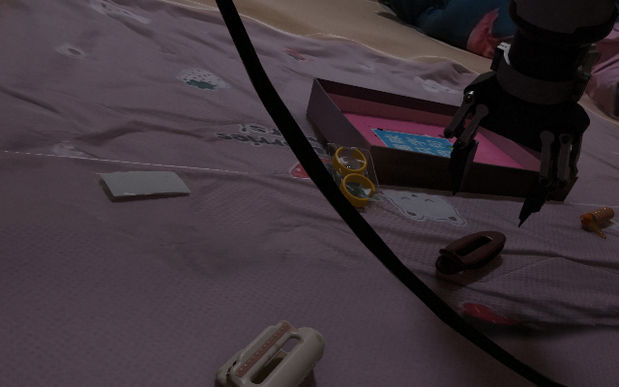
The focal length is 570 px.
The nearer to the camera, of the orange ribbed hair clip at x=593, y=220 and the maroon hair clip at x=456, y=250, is the maroon hair clip.
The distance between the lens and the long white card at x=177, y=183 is 53.0 cm.
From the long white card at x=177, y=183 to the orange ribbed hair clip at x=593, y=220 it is 50.2 cm.
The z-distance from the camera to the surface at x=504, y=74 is 41.5 cm.
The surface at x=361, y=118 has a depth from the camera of 86.1 cm.
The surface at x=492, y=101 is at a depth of 44.3 cm.
